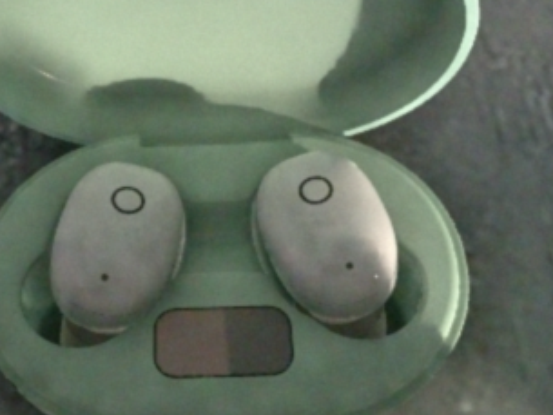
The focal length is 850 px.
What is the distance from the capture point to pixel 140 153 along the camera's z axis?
0.110 metres

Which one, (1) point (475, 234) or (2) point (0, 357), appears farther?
(1) point (475, 234)

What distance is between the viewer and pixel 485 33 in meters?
0.148

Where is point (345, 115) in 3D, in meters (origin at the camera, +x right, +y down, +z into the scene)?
(0.009, -0.012, 0.116)

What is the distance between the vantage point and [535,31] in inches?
5.84

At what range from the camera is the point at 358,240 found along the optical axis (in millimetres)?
97

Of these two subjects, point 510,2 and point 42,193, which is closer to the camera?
point 42,193

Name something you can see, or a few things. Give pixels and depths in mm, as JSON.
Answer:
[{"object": "white earbud", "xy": [104, 231], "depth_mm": 96}]

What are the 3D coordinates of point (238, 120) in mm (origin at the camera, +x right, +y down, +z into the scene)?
(-5, -12, 117)

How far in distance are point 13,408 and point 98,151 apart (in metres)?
0.036

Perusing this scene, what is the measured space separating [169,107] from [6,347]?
0.132 ft

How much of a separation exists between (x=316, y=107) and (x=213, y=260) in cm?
2.8

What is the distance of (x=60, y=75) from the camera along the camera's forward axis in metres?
0.112

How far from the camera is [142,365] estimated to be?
0.095 m

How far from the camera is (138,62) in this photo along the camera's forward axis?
113 millimetres

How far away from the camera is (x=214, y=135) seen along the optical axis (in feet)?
0.381

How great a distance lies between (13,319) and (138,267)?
1.6 cm

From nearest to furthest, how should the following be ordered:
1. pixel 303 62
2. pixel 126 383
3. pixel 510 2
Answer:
pixel 126 383
pixel 303 62
pixel 510 2
